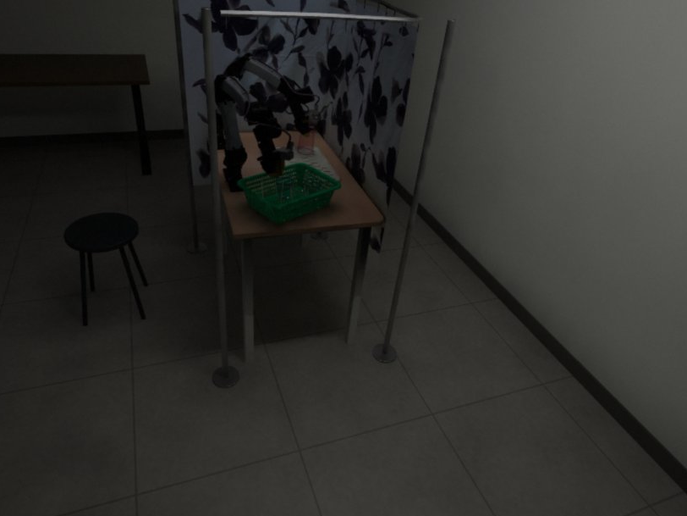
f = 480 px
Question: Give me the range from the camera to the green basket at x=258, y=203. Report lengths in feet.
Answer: about 6.2 ft

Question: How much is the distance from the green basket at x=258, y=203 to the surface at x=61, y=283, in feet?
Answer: about 4.6 ft

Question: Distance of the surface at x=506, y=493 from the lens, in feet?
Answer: about 6.1 ft

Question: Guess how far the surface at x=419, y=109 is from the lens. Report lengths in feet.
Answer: about 11.1 ft

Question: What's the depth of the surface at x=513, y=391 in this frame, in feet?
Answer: about 7.5 ft

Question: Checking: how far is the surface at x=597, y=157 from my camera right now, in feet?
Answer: about 6.9 ft

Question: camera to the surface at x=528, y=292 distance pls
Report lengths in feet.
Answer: about 8.6 ft

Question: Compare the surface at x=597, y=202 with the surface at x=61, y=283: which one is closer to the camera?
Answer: the surface at x=597, y=202

